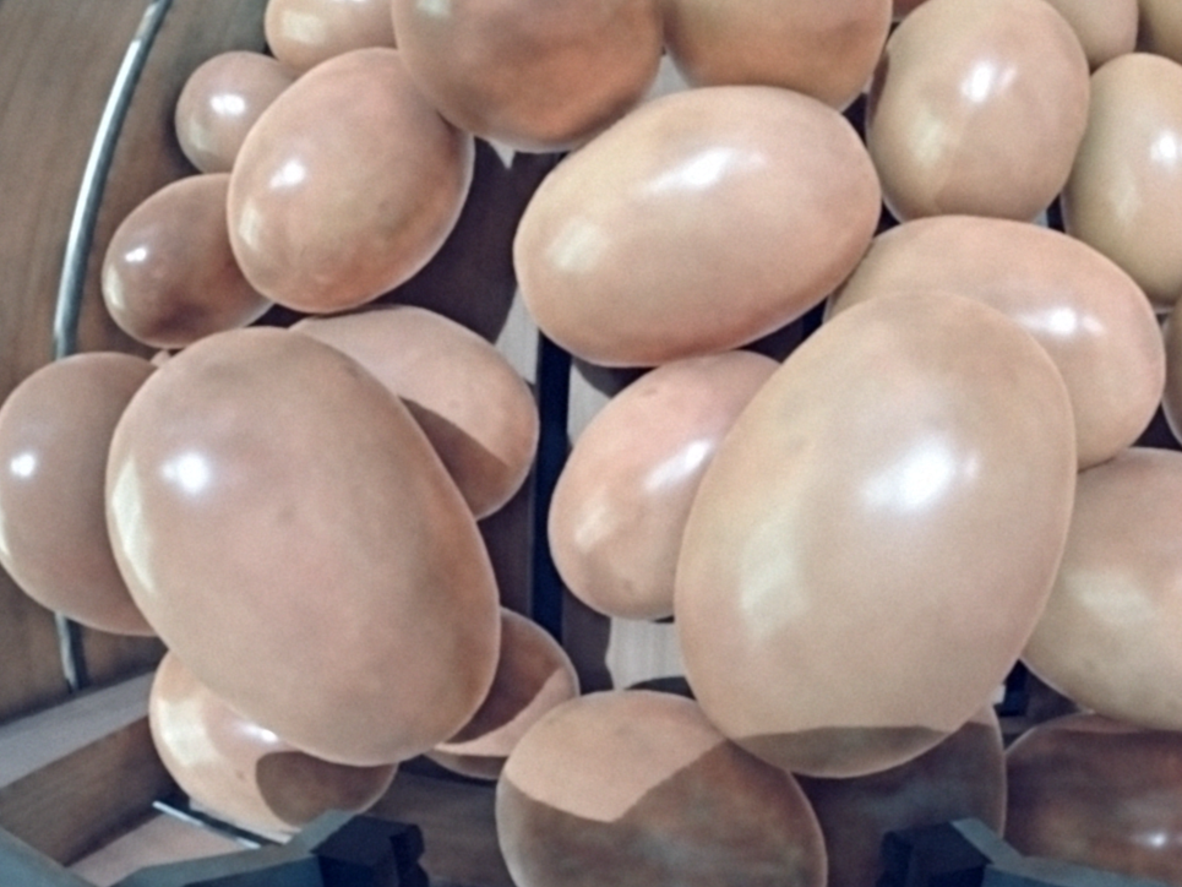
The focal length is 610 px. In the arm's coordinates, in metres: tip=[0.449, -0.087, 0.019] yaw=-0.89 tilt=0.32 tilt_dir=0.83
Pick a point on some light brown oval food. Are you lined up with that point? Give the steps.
Light brown oval food: at (322, 163)
Spot straight below the gripper: (666, 827)
Gap right in the picture ≈ -0.065 m
Gap up in the picture ≈ 0.120 m
Picture right, in the arm's axes = (cos(yaw), sin(yaw)) = (cos(-0.89), sin(-0.89)) = (0.629, -0.777)
Picture up, in the arm's axes = (-sin(yaw), cos(yaw)) = (0.777, 0.629)
Move = gap right × picture right + gap up × picture up = -0.065 × (0.629, -0.777) + 0.120 × (0.777, 0.629) = (0.052, 0.126) m
Goal = tip + move = (0.449, -0.087) + (0.052, 0.126) = (0.501, 0.039) m
Distance to move = √(0.052² + 0.126²) = 0.136 m
Lined up (within 0.02 m)? 0.136 ≥ 0.02, so no
